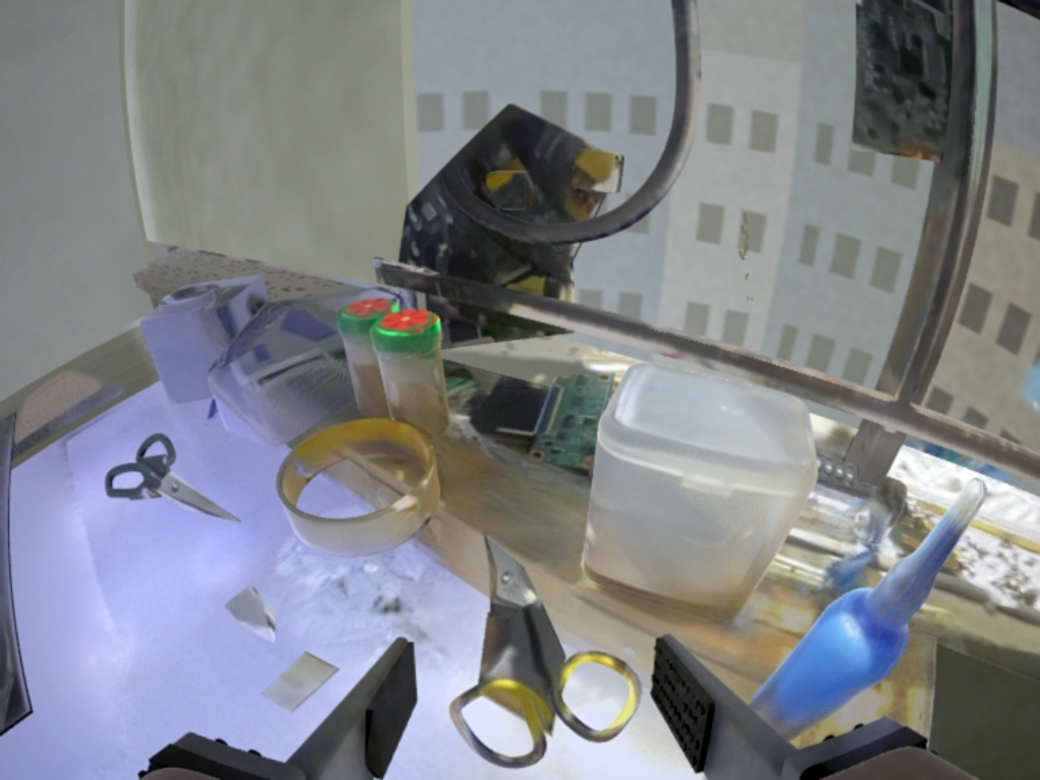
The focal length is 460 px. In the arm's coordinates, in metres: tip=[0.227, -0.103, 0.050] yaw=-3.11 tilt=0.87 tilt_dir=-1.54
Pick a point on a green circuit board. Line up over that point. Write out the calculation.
Green circuit board: at (559, 438)
Going straight down, the gripper lands at: (535, 679)
Offset right in the picture ≈ 0.017 m
Offset up in the picture ≈ 0.140 m
Picture right, in the arm's axes = (cos(yaw), sin(yaw)) = (cos(-3.11), sin(-3.11)) = (-1.000, -0.032)
Picture up, in the arm's axes = (-sin(yaw), cos(yaw)) = (0.032, -1.000)
Move = offset right × picture right + offset up × picture up = 0.017 × (-1.000, -0.032) + 0.140 × (0.032, -1.000) = (-0.013, -0.141) m
Target = tip + move = (0.227, -0.103) + (-0.013, -0.141) = (0.214, -0.244) m
Distance to move = √((-0.013)² + (-0.141)²) = 0.142 m
Lined up before the move (within 0.02 m)? 0.142 ≥ 0.02, so no
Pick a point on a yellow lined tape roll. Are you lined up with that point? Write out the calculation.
Yellow lined tape roll: at (381, 438)
Going straight down, the gripper lands at: (535, 679)
Offset right in the picture ≈ -0.087 m
Offset up in the picture ≈ 0.143 m
Picture right, in the arm's axes = (cos(yaw), sin(yaw)) = (cos(-3.11), sin(-3.11)) = (-1.000, -0.032)
Picture up, in the arm's axes = (-sin(yaw), cos(yaw)) = (0.032, -1.000)
Move = offset right × picture right + offset up × picture up = -0.087 × (-1.000, -0.032) + 0.143 × (0.032, -1.000) = (0.092, -0.140) m
Target = tip + move = (0.227, -0.103) + (0.092, -0.140) = (0.319, -0.243) m
Distance to move = √(0.092² + (-0.140)²) = 0.168 m
Lined up (within 0.02 m)? 0.168 ≥ 0.02, so no
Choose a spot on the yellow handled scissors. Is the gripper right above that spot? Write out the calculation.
Yellow handled scissors: at (517, 662)
Going straight down, the gripper lands at: (535, 679)
Offset right in the picture ≈ -0.006 m
Offset up in the picture ≈ 0.007 m
Picture right, in the arm's axes = (cos(yaw), sin(yaw)) = (cos(-3.11), sin(-3.11)) = (-1.000, -0.032)
Picture up, in the arm's axes = (-sin(yaw), cos(yaw)) = (0.032, -1.000)
Move = offset right × picture right + offset up × picture up = -0.006 × (-1.000, -0.032) + 0.007 × (0.032, -1.000) = (0.006, -0.007) m
Target = tip + move = (0.227, -0.103) + (0.006, -0.007) = (0.233, -0.110) m
Distance to move = √(0.006² + (-0.007)²) = 0.009 m
Lined up (within 0.02 m)? 0.009 < 0.02, so yes
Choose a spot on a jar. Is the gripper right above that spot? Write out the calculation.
Jar: at (404, 381)
Going straight down, the gripper lands at: (535, 679)
Offset right in the picture ≈ -0.067 m
Offset up in the picture ≈ 0.144 m
Picture right, in the arm's axes = (cos(yaw), sin(yaw)) = (cos(-3.11), sin(-3.11)) = (-1.000, -0.032)
Picture up, in the arm's axes = (-sin(yaw), cos(yaw)) = (0.032, -1.000)
Move = offset right × picture right + offset up × picture up = -0.067 × (-1.000, -0.032) + 0.144 × (0.032, -1.000) = (0.072, -0.142) m
Target = tip + move = (0.227, -0.103) + (0.072, -0.142) = (0.299, -0.245) m
Distance to move = √(0.072² + (-0.142)²) = 0.159 m
Lined up (within 0.02 m)? 0.159 ≥ 0.02, so no
